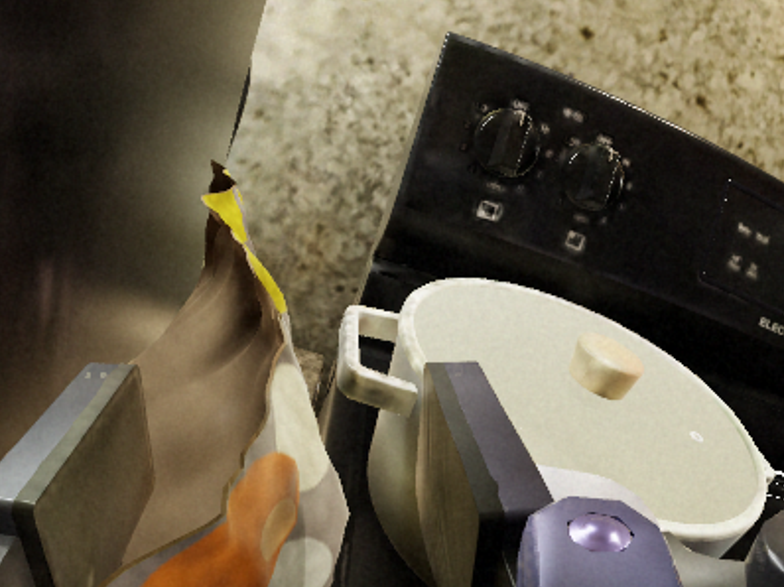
Relative to the jaws, the side-to-side position of the range knob at (x=582, y=172) is 0.198 meters right.
In the left-right direction, the point at (x=67, y=64) is displaced from the claw by 0.087 meters left.
Depth-wise, along the approach, the range knob at (x=582, y=172) lies in front of the fingers by 0.354 meters.
Along where the gripper points, the separation between its tips and the point at (x=67, y=64) is 0.134 meters.
